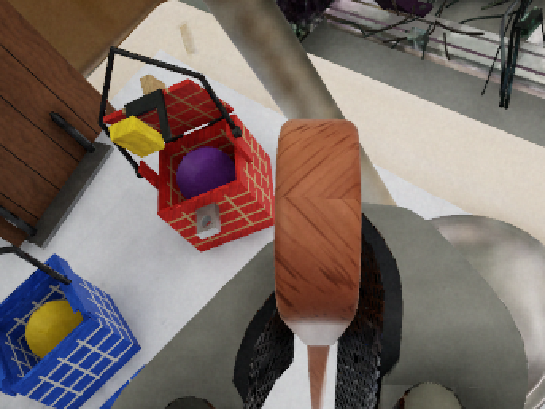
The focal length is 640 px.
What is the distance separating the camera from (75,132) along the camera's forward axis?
633 millimetres

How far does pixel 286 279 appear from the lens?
0.216 feet

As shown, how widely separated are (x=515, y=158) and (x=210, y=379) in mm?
407

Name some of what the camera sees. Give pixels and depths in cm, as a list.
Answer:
- brown wooden paddle (312, 201): 6.5 cm
- steel stand (248, 21): 19.6 cm
- rack (85, 169): 64.4 cm
- red basket (191, 222): 48.5 cm
- blue basket (94, 358): 47.2 cm

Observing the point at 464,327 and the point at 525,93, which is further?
the point at 525,93

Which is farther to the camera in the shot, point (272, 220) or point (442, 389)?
point (272, 220)

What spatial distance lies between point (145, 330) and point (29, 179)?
0.699ft

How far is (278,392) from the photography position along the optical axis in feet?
1.374

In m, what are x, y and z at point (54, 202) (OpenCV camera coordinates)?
(-0.213, -0.001, 0.637)

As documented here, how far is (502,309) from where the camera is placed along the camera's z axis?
0.275 feet

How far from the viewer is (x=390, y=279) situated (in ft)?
0.286

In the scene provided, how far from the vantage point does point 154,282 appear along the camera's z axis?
1.721 ft

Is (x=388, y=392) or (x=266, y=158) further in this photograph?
(x=266, y=158)

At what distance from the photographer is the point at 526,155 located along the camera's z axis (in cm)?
45.1

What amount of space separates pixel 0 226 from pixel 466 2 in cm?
120.2

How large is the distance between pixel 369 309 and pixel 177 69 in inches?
14.10

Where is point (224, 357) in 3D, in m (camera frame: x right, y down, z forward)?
(-0.007, 0.024, 0.100)

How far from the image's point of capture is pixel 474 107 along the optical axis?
1.285 m
